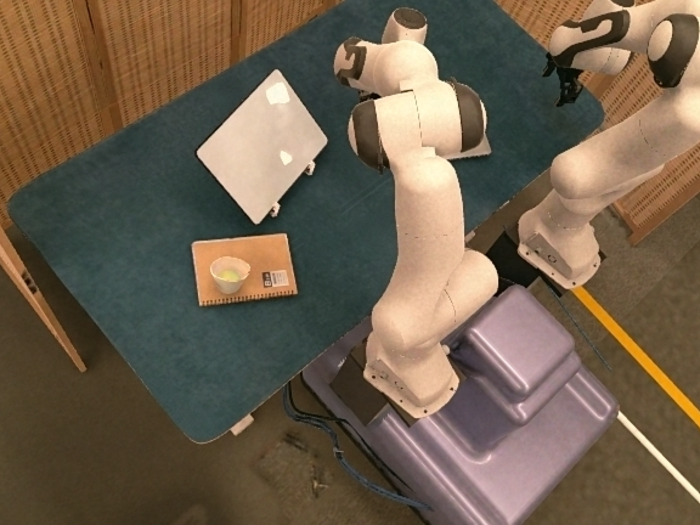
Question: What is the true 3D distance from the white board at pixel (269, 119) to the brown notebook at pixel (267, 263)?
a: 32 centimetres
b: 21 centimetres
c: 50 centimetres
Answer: a

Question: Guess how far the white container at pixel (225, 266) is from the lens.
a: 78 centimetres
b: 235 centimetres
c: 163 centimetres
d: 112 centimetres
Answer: c

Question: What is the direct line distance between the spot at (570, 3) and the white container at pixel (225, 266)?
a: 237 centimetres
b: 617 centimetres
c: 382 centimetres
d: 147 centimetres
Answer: d

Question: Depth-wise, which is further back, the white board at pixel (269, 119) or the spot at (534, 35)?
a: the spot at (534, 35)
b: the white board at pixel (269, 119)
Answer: a

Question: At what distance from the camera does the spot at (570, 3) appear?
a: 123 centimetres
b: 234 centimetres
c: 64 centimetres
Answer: b

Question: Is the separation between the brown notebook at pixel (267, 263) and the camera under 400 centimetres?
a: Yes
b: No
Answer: a

